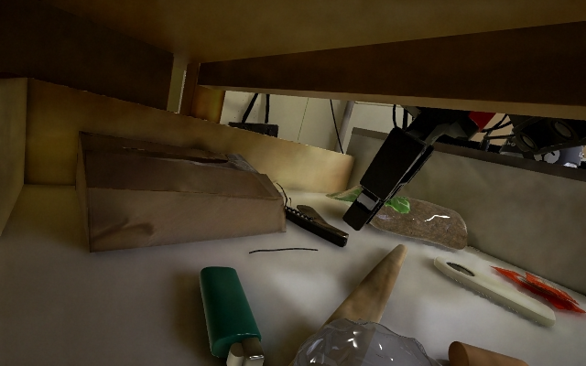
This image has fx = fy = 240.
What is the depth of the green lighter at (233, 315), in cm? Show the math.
Physical size: about 2.3 cm
Edges: (206, 320), (252, 313)
Size in the image = sqrt((252 - 206)^2 + (320 - 313)^2) = 47 px
Depth = focal length * physical size / size in the image = 240 * 2.3 / 47 = 11.7 cm
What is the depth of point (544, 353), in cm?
17.5
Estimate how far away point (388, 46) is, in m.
0.130
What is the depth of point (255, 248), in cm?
21.9
